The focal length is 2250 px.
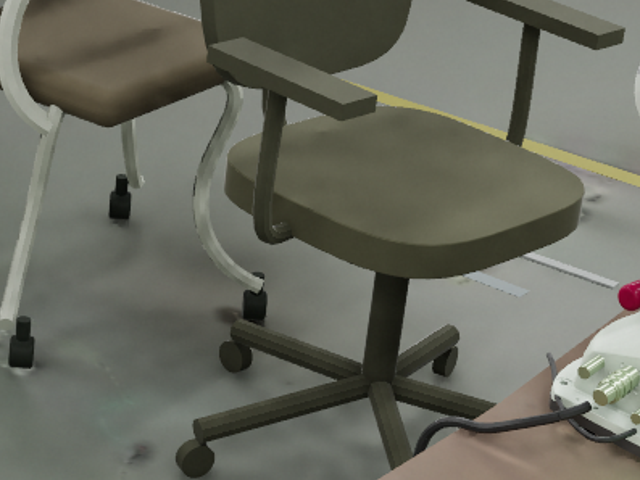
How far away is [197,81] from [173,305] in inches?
18.27

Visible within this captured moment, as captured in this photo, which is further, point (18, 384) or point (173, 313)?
point (173, 313)

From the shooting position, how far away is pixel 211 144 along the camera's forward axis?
12.610 ft

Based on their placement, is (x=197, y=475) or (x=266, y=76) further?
(x=197, y=475)

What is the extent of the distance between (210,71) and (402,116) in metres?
0.353

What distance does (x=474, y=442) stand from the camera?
2153mm

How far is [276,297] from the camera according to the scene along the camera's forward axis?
407.8 cm

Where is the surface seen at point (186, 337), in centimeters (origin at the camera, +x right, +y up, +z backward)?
(-23.1, -16.8, -388.8)

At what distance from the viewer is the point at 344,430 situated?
364.7 centimetres

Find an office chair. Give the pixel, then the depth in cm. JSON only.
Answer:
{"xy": [395, 174], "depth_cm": 339.5}

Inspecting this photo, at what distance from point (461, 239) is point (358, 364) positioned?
0.452 meters

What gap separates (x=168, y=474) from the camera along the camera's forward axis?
3457mm

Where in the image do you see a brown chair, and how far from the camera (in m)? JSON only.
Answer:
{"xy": [99, 33], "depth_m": 3.823}

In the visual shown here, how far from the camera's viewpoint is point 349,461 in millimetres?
3557

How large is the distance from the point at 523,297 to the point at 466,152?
2.439ft

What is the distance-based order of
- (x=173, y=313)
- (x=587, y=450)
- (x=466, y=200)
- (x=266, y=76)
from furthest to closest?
(x=173, y=313)
(x=466, y=200)
(x=266, y=76)
(x=587, y=450)

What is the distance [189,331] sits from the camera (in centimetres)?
391.2

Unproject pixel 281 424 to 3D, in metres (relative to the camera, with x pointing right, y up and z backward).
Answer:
(-0.063, -0.298, -3.643)

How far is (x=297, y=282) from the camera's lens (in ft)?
13.597
